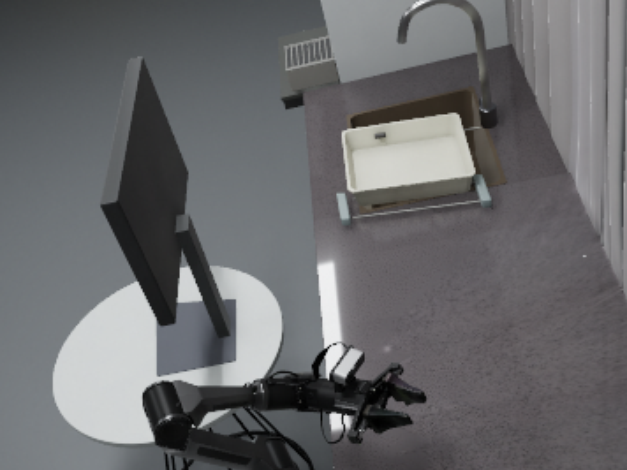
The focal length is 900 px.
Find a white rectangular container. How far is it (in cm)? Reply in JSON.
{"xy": [384, 168], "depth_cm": 230.3}
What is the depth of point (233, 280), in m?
2.355
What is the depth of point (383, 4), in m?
2.497
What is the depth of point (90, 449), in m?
2.963
